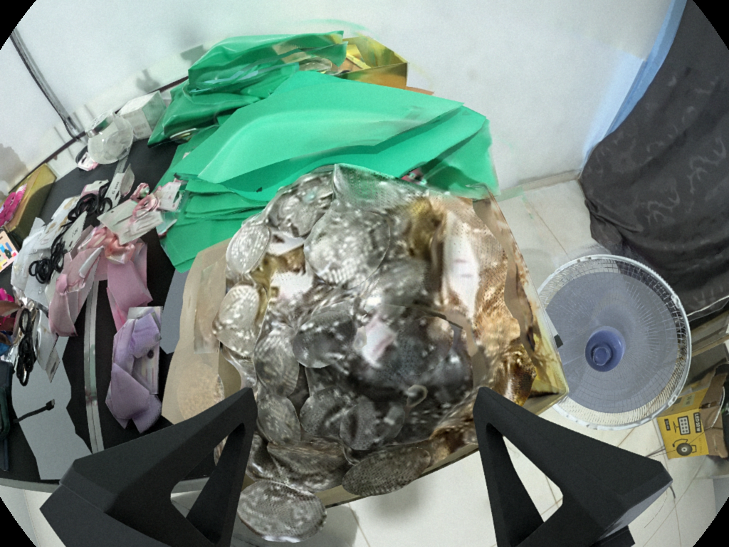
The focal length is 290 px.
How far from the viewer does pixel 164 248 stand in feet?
0.86

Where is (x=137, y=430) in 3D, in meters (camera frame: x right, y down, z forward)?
(-0.200, 0.139, 0.179)

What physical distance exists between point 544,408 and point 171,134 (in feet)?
1.76

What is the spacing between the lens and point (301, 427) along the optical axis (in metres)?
0.12

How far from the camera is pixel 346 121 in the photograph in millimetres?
209

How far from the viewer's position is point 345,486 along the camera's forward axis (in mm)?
120

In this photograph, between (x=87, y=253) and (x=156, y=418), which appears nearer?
(x=156, y=418)

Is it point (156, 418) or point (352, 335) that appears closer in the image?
point (352, 335)

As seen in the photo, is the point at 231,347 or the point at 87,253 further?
the point at 87,253

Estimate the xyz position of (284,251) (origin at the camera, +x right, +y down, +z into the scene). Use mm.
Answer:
(-44, -12, 159)

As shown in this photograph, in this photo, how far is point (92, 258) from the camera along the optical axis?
0.21 m

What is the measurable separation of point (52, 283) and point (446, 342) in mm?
446

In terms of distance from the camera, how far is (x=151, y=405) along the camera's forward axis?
0.18 metres

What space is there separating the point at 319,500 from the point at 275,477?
26 millimetres

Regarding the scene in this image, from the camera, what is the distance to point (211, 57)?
0.988 feet

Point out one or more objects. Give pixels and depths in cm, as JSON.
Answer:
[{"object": "hair tie card", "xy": [112, 196], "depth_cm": 28.4}, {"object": "lilac bows", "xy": [129, 405], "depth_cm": 17.1}, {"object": "green bags", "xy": [319, 122], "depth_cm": 20.8}]

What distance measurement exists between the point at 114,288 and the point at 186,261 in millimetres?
86

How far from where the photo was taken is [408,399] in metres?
0.11
